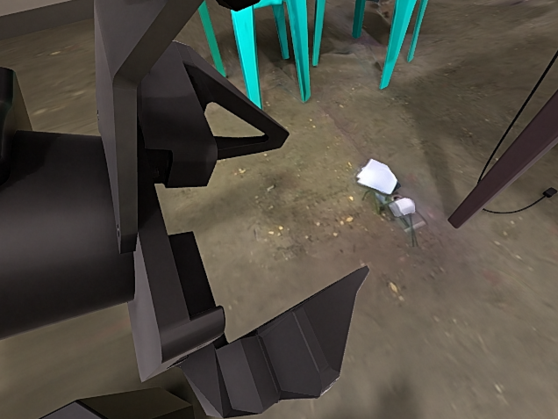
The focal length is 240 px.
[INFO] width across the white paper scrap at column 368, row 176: 14.0 cm
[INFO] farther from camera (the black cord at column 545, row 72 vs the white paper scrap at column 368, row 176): The white paper scrap
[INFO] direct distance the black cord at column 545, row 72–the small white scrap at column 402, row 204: 39.6 cm
